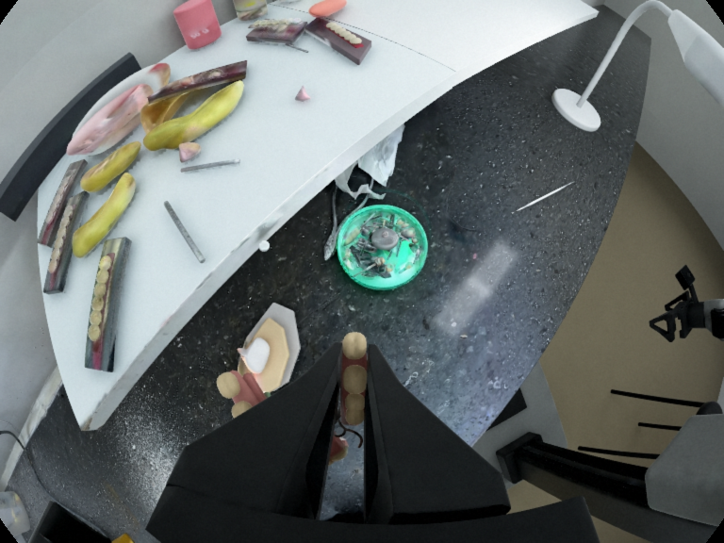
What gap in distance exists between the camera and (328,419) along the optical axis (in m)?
0.092

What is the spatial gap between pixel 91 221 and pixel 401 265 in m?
0.324

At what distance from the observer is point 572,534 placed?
0.081ft

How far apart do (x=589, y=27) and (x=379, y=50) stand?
1493 mm

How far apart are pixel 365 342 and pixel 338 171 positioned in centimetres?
9.3

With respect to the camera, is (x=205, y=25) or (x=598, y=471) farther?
(x=598, y=471)

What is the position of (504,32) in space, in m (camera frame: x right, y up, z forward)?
(0.138, 0.230, 0.204)

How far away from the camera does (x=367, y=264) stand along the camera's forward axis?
37.2 centimetres

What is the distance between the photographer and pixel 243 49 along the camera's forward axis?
0.189m

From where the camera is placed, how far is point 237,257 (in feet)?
0.435

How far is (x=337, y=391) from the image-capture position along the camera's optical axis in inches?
3.90

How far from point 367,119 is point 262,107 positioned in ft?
0.215

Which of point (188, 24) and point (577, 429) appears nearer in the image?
point (188, 24)

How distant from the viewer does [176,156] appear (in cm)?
14.8

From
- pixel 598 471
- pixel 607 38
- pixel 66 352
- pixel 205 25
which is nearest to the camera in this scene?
pixel 66 352

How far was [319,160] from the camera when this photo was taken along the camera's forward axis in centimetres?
14.2

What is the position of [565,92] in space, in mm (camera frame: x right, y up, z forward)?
(464, 408, 494)
